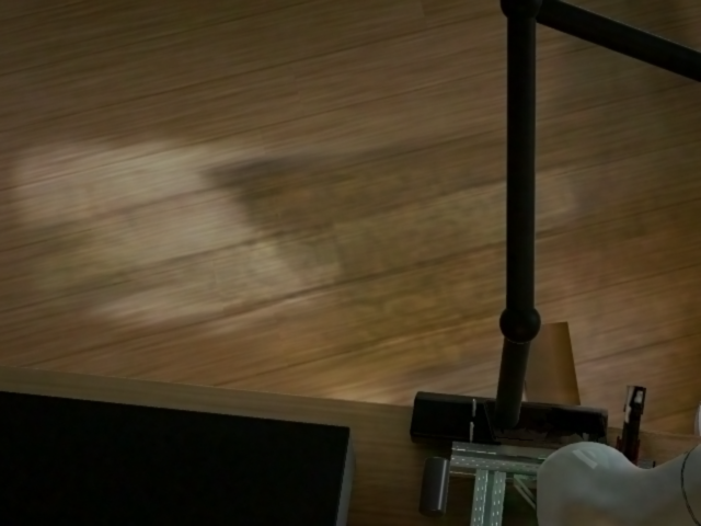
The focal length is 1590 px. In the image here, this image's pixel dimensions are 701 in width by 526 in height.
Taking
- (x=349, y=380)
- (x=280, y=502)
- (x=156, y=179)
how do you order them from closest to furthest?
(x=280, y=502)
(x=349, y=380)
(x=156, y=179)

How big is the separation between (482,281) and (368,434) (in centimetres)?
97.3

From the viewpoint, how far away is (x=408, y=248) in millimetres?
3087

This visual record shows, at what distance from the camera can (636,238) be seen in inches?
120.64

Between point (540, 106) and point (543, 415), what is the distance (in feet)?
4.193

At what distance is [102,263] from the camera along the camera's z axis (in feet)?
10.221

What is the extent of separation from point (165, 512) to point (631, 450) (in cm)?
59.2

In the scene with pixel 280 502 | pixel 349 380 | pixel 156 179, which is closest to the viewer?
pixel 280 502

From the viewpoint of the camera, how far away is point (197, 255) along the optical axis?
3.109 m

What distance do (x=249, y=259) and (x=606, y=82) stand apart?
2.665 ft

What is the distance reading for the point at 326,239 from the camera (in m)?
3.107

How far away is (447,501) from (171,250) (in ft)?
3.946

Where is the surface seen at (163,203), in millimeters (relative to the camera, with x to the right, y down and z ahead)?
(-372, -119, 3169)

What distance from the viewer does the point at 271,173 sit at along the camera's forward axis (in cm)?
318.4

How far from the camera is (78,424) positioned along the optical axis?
2031 mm

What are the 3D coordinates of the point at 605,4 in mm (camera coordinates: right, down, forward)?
(531, -538, 3319)

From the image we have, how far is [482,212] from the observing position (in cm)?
311.3

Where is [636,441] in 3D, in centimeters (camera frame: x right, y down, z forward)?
(36.5, 22.7, 202.5)

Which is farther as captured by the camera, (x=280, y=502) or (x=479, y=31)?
(x=479, y=31)

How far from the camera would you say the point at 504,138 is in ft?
10.453

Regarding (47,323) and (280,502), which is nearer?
(280,502)

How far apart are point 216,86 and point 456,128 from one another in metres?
0.507
